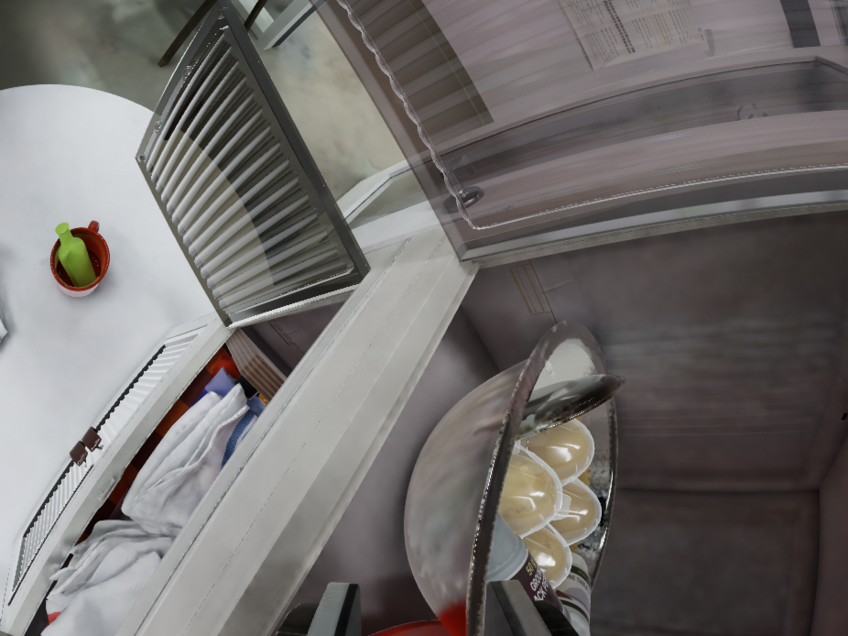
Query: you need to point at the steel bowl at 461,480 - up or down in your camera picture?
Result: Up.
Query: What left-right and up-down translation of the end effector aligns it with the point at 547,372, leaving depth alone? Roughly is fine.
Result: Right 0.08 meters and up 0.07 meters.
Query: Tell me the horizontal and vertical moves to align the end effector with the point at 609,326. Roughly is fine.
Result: Right 0.12 meters and up 0.09 meters.
